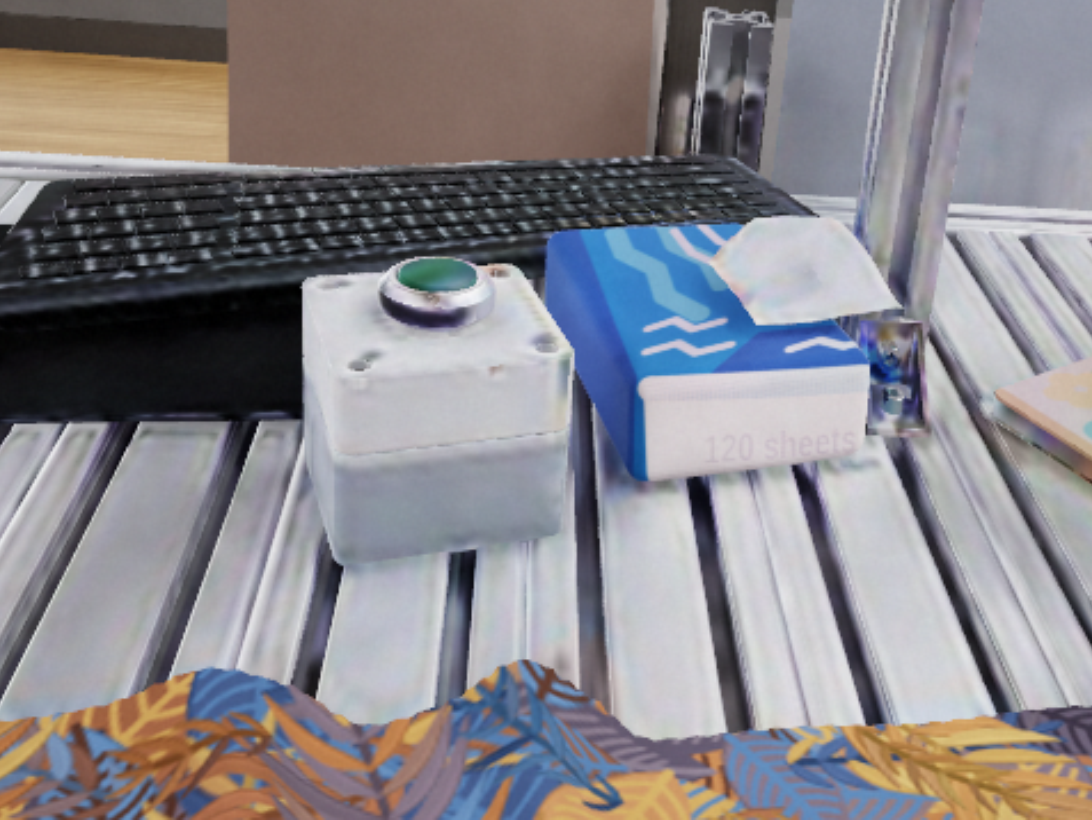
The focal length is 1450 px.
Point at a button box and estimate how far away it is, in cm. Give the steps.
Location: (390, 413)
Edge pixels: (435, 256), (443, 551)
Size in the image = √((443 - 435)² + (551 - 256)²) = 295 px
Real size ≈ 9.4 cm
Distance = focal length × real size / size in the image = 1450 × 9.4 / 295 = 46.2 cm
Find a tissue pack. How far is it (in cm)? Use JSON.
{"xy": [768, 353], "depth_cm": 52.4}
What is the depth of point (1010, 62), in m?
0.99
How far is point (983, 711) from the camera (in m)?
0.42
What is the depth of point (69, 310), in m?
0.53
